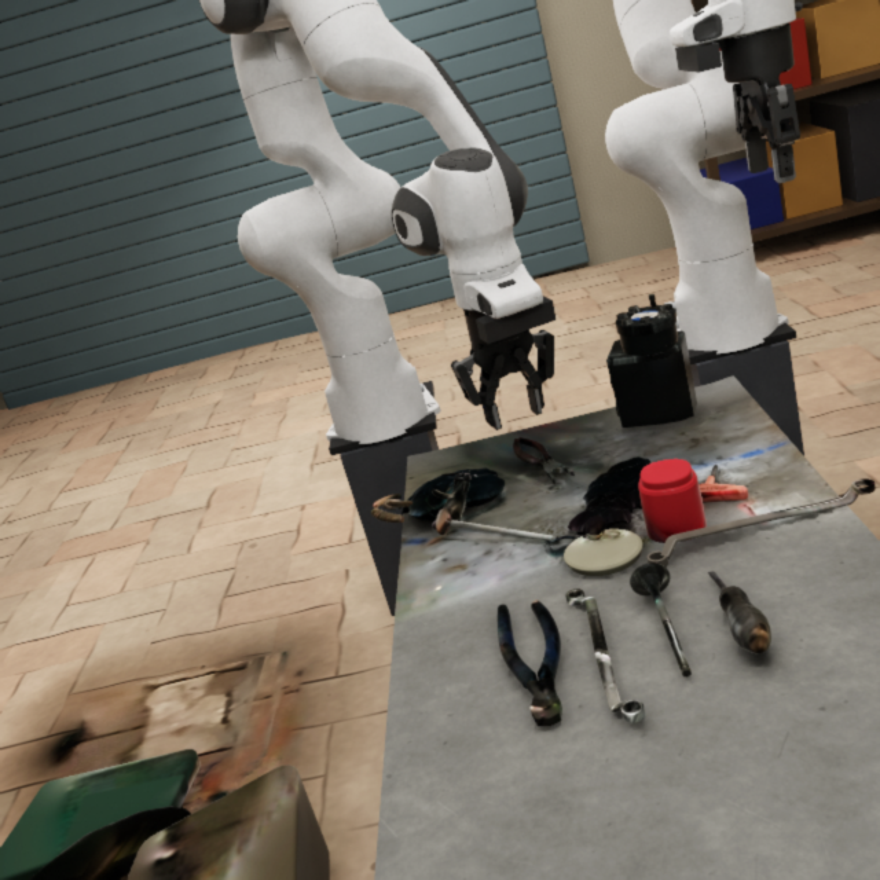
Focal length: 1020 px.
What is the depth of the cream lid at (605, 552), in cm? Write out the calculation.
True size ≈ 8.2 cm
Edges: (566, 562), (642, 543)
Size in the image = √((642 − 566)² + (562 − 543)²) = 78 px
Distance from the camera = focal length × true size ÷ size in the image = 1020 × 8.2 ÷ 78 = 107.2 cm
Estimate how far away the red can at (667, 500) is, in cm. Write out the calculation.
True size ≈ 6.2 cm
Edges: (642, 506), (701, 493)
Size in the image = √((701 − 642)² + (506 − 493)²) = 60 px
Distance from the camera = focal length × true size ÷ size in the image = 1020 × 6.2 ÷ 60 = 105.4 cm
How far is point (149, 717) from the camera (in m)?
1.577
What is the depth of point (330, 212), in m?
1.465
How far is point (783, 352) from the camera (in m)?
1.539
